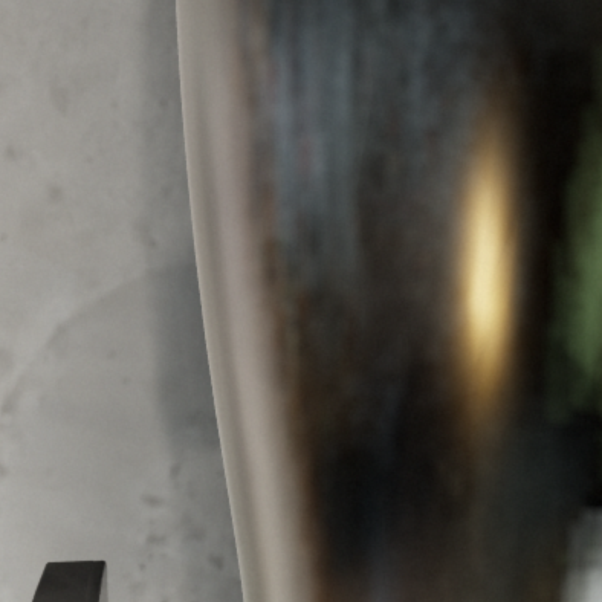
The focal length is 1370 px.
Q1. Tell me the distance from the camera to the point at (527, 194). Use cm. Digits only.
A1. 13.5

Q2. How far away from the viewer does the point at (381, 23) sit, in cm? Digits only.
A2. 13.7

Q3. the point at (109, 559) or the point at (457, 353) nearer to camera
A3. point at (457, 353)

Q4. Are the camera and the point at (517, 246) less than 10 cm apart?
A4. no

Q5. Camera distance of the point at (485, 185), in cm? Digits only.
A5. 13.5

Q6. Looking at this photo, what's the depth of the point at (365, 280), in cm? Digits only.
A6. 14.2

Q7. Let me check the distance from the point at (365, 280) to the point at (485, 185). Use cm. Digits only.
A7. 1.6

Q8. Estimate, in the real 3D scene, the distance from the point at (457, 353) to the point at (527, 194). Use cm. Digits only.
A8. 1.7

